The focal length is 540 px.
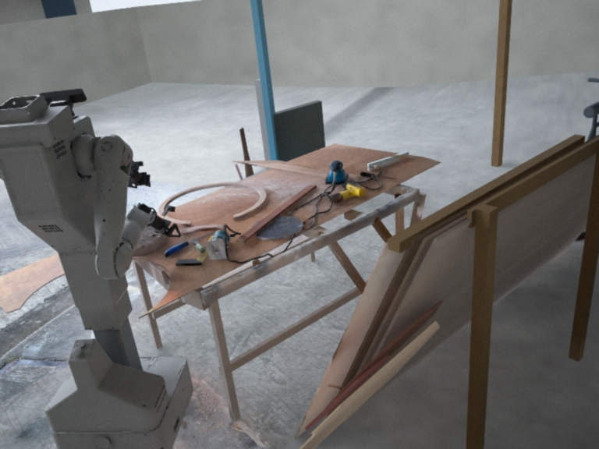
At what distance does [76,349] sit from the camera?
2117mm

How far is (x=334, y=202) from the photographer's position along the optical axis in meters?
2.849

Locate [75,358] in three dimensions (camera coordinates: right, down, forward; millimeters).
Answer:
(-890, 534, 2124)

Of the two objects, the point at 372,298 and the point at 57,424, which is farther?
the point at 57,424

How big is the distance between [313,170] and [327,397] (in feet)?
4.960

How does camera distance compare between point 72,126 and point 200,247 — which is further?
point 200,247

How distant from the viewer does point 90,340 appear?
217.2cm

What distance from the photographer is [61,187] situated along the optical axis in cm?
190.4

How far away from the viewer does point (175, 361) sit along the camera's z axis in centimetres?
265.8

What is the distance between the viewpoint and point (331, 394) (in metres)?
2.369

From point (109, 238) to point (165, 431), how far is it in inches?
37.40

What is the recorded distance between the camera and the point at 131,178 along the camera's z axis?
280.7cm

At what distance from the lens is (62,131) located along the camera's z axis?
1.855 meters

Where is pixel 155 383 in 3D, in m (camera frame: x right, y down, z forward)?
(-0.629, 0.694, 2.339)

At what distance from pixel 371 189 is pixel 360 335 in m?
1.106

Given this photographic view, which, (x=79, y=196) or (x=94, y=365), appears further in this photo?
(x=94, y=365)

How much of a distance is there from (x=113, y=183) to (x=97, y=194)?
6.8cm

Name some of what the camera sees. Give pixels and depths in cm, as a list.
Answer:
- whitish rectangular bar (388, 160): 334.5 cm
- reddish-brown wood strip (285, 206): 283.2 cm
- grey round disc (288, 228): 262.2 cm
- long wooden strip (313, 169): 339.8 cm
